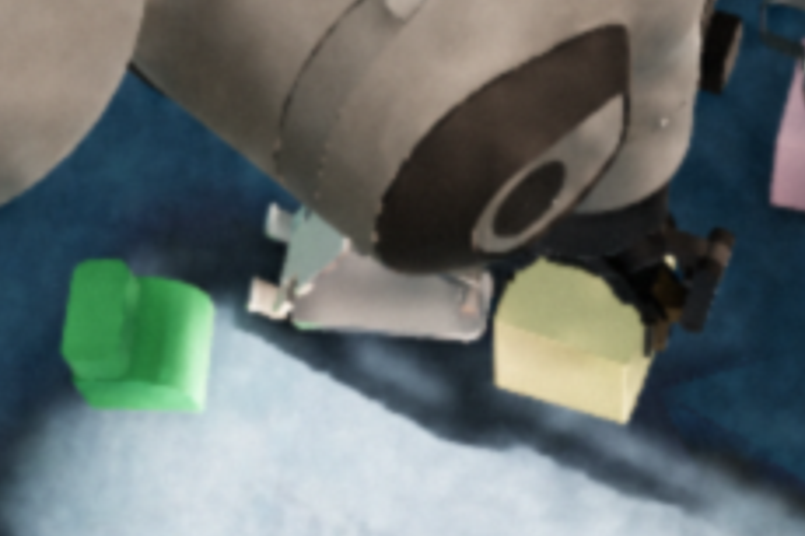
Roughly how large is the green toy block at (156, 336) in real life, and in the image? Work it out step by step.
Physical size ≈ 7.8 cm
Endpoints: (63, 333), (209, 338)
Size in pixels = √((209 − 63)² + (338 − 333)²) = 146 px
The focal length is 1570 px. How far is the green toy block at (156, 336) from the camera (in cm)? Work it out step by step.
Distance from the camera = focal length × physical size ÷ size in pixels = 1570 × 7.8 ÷ 146 = 83.9 cm
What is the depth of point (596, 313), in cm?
75.8
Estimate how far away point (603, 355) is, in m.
0.748
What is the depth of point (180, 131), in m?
0.952
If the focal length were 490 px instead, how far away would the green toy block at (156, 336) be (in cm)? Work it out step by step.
Distance from the camera = focal length × physical size ÷ size in pixels = 490 × 7.8 ÷ 146 = 26.2 cm
